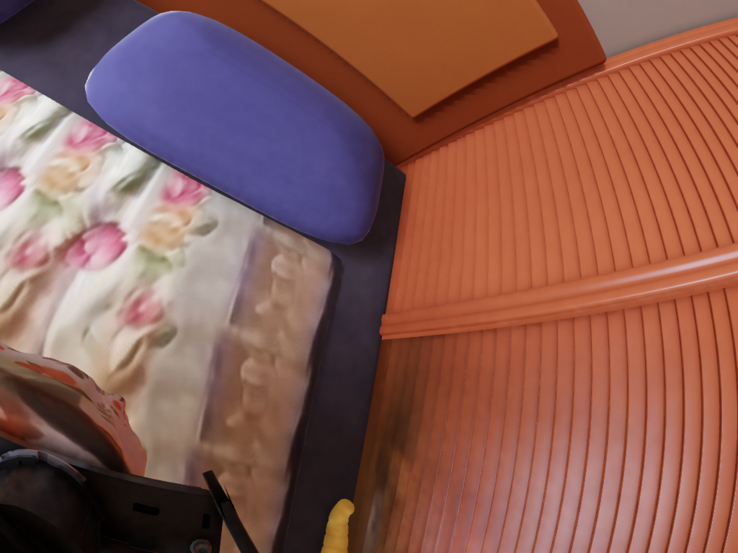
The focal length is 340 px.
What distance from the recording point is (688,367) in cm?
26.4

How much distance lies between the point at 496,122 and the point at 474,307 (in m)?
0.436

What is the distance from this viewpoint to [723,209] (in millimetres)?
251

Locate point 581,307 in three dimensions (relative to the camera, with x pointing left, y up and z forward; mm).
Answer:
(-276, -40, 374)

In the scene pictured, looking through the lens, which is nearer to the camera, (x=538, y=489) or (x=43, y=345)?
(x=43, y=345)

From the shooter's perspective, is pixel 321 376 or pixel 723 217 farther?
pixel 321 376

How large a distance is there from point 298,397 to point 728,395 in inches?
23.77

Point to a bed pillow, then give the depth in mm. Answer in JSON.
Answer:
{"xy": [229, 119], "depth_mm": 403}

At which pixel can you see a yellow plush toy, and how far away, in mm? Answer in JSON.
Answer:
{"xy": [336, 522], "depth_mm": 441}

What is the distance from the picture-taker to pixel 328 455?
50.4 cm

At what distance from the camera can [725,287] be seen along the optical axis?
244 mm

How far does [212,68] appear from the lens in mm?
383

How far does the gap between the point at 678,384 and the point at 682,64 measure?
557mm

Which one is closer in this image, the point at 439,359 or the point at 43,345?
the point at 43,345

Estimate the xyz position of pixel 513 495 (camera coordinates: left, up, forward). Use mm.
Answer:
(-199, -302, 362)

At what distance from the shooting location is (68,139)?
12.69 inches

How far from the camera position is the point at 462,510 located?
0.402 meters

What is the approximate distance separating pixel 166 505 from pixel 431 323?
481 mm

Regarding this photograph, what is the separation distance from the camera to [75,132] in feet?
1.082
